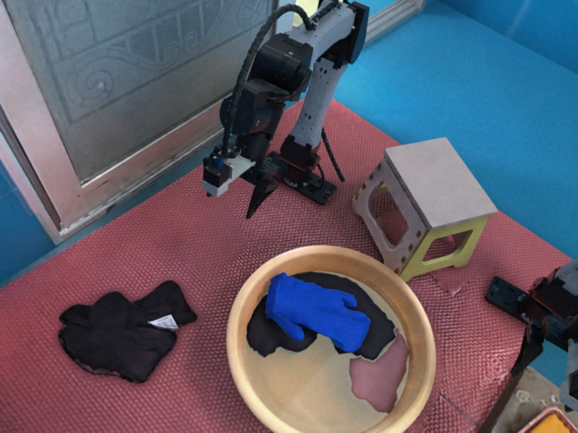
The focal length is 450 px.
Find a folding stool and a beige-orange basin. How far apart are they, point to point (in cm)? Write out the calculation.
Folding stool: pixel (430, 165), depth ≈ 94.6 cm
Beige-orange basin: pixel (306, 390), depth ≈ 79.8 cm
Offset across the image ≈ 49.4 cm
Depth offset = 94.6 − 79.8 = 14.8 cm
Total distance = √(offset across the image² + depth offset²) = √(49.4² + 14.8²) = 51.6 cm
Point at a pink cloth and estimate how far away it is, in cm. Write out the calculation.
Location: (387, 380)
Edges: (352, 358), (404, 375)
Span in pixels = √((404 − 352)² + (375 − 358)²) = 55 px
True span ≈ 9.9 cm
Depth = focal length × true span ÷ span in pixels = 450 × 9.9 ÷ 55 = 81.0 cm
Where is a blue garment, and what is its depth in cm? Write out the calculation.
Location: (309, 301)
Edges: (266, 298), (367, 332)
Span in pixels = √((367 − 266)² + (332 − 298)²) = 107 px
True span ≈ 19.9 cm
Depth = focal length × true span ÷ span in pixels = 450 × 19.9 ÷ 107 = 83.7 cm
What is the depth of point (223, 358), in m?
0.87
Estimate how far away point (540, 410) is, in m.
0.86
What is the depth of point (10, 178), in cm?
77.3
